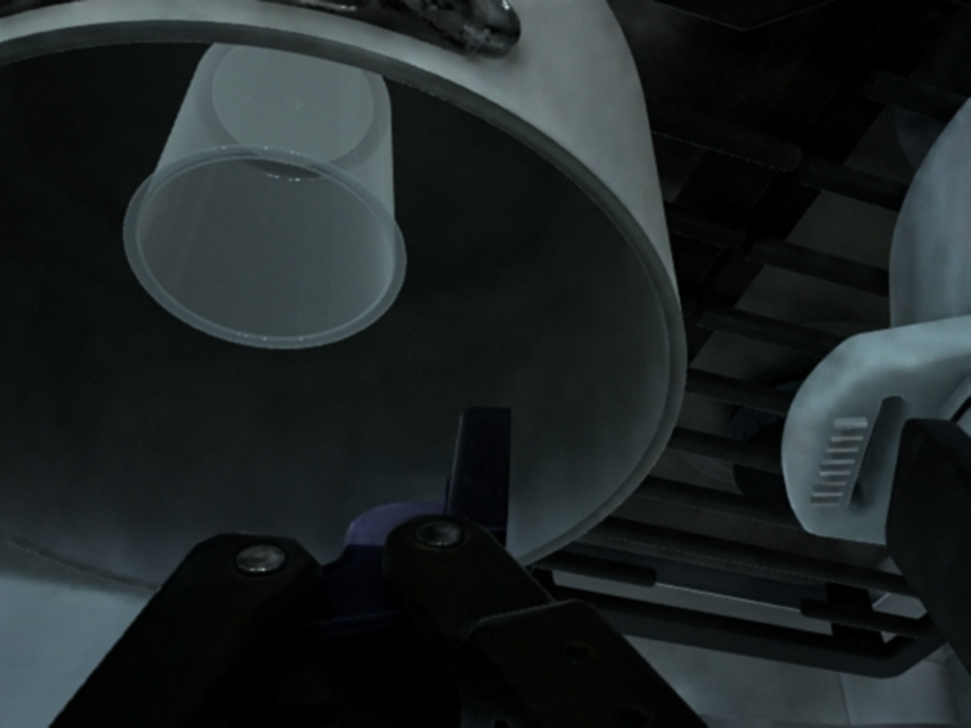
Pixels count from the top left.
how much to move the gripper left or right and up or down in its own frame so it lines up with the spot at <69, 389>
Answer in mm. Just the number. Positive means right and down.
[-160, 57]
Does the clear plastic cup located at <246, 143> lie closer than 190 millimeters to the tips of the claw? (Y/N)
Y.
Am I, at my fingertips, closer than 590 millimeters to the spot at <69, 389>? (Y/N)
Y.
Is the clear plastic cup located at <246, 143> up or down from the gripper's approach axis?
up
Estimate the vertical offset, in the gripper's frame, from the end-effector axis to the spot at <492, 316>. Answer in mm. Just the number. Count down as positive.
47
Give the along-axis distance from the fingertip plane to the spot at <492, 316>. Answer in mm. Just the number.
204
